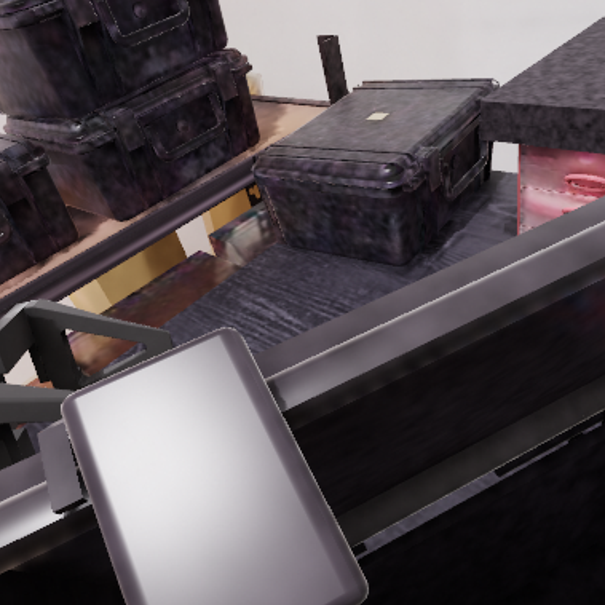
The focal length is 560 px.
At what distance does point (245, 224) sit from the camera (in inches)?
41.45

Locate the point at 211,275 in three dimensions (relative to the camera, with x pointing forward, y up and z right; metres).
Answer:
(0.961, 0.041, -0.149)

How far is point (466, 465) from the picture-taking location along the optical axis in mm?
266

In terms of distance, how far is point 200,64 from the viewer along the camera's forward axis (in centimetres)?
75.1

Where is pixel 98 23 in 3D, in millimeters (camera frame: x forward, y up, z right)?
(634, 283, -207)

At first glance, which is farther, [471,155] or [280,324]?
[471,155]

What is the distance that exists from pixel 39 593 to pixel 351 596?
3.99 inches

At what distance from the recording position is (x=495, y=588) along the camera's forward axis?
30.8 centimetres

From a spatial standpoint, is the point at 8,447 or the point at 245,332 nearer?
the point at 8,447

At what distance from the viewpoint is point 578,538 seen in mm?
319

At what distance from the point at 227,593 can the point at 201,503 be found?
0.41 inches

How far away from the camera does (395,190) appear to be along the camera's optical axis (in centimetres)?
57.7

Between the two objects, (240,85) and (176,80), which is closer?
(176,80)

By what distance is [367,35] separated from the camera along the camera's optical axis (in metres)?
1.41

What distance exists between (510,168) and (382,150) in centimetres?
81.3

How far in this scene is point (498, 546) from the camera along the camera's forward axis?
0.29m

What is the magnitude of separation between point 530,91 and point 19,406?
49.1 cm

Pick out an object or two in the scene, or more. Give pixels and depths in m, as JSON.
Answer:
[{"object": "black flat slab", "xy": [572, 142], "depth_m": 0.484}]
